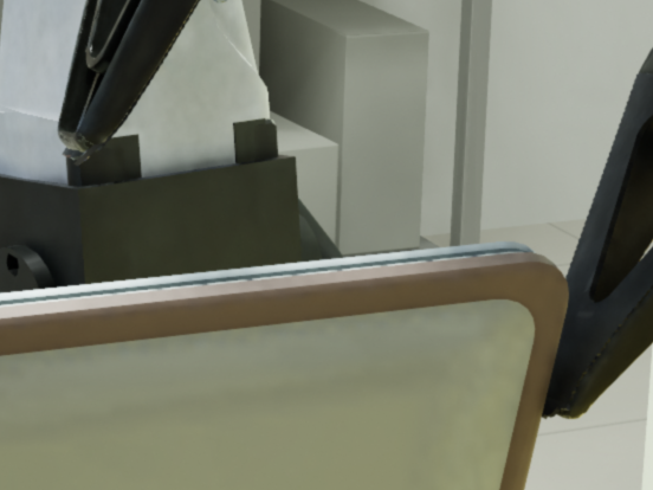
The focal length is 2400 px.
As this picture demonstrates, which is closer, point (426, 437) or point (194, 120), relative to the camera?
point (426, 437)

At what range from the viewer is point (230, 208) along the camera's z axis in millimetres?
620

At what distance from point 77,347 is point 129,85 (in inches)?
1.61

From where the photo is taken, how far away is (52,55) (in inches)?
23.96

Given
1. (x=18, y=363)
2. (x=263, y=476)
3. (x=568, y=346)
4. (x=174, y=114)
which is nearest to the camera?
(x=18, y=363)

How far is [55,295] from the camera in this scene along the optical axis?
367mm

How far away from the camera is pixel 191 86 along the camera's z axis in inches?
24.16

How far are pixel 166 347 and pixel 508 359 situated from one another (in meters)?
0.062

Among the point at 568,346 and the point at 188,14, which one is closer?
the point at 188,14

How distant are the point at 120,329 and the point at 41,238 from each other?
0.820 ft

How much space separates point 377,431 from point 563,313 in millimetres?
38

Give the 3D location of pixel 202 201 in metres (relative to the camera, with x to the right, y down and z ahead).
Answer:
(-0.032, -0.011, 0.615)

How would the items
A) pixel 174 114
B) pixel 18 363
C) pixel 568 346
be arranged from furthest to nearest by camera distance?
pixel 174 114
pixel 568 346
pixel 18 363

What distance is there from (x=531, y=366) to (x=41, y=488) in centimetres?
8.8

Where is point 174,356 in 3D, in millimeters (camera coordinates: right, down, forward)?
(-24, 17, 372)

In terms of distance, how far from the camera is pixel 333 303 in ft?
1.248

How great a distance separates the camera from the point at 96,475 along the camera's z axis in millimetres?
373

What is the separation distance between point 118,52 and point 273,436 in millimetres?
67

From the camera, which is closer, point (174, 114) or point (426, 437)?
point (426, 437)

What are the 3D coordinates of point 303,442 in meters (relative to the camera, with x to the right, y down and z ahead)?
(-0.004, 0.032, 0.387)

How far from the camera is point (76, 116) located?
0.383 meters

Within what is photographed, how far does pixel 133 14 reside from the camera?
37.1 centimetres

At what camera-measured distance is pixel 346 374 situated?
0.385 m
